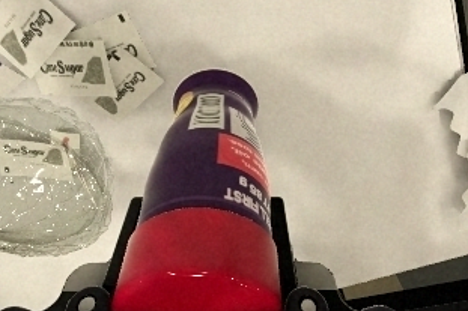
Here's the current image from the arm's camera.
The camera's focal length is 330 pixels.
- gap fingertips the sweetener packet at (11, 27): 172 mm
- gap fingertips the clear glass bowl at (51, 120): 122 mm
